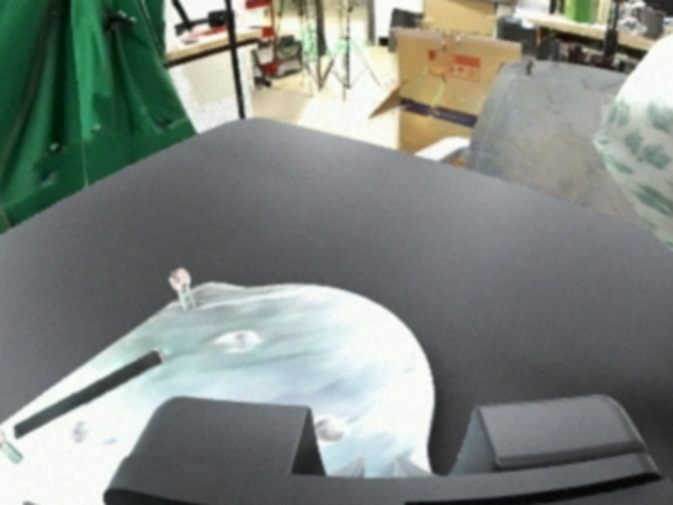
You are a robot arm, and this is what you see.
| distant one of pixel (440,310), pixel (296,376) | Pixel (440,310). |
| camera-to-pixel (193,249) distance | 331mm. |
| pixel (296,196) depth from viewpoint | 388mm. |
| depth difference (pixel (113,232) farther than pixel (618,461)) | 326mm. |
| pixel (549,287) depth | 270mm. |
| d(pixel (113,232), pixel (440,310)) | 289mm. |
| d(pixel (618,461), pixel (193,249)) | 328mm. |
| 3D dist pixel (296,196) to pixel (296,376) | 216mm. |
